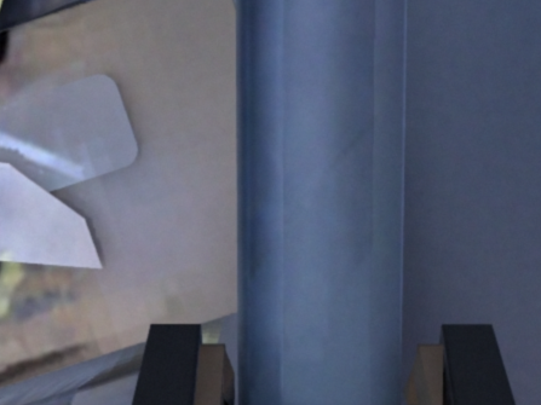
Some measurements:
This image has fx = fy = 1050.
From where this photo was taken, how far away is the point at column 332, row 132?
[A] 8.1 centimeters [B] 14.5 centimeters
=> [A]
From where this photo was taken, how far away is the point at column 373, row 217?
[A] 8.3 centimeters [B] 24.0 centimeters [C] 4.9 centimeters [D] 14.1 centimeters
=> [A]
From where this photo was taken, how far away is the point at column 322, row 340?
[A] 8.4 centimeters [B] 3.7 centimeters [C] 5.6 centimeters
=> [A]
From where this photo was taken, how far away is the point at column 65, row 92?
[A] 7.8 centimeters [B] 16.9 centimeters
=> [B]
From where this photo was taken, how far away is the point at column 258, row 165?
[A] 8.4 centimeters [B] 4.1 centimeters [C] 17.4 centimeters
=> [A]
